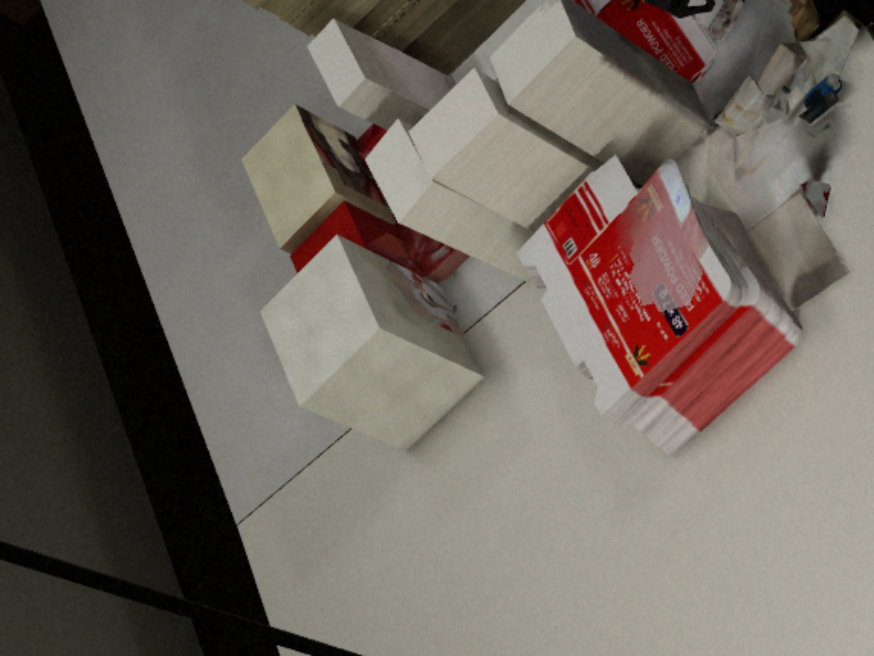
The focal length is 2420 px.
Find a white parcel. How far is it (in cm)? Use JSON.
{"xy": [385, 369], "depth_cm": 350.3}
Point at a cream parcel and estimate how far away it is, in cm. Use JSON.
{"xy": [301, 191], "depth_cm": 370.1}
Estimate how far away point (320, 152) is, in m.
3.716
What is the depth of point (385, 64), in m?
3.597
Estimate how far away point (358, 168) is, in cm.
378.7
